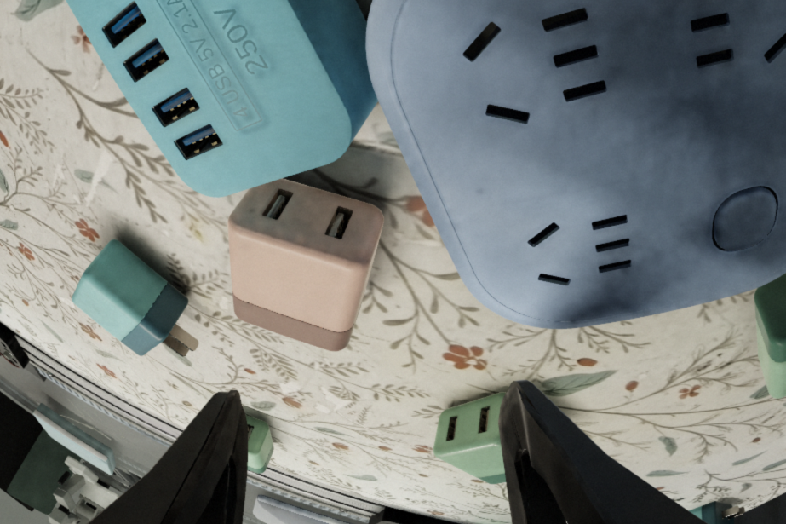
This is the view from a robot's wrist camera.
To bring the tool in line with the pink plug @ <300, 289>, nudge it left.
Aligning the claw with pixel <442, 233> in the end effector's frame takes 1.5 centimetres right and 3.8 centimetres up.
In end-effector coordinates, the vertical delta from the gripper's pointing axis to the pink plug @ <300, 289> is 0.8 centimetres up.
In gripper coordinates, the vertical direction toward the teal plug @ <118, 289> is down.
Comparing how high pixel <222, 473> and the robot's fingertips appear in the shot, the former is lower.
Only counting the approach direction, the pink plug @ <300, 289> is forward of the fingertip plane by 3.6 centimetres.
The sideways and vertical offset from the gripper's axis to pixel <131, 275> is 9.9 centimetres left and 2.4 centimetres down.
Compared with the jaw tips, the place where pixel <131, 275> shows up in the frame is higher.
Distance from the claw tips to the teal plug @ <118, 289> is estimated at 12.6 centimetres.
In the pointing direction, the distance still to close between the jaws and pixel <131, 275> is 8.0 centimetres.
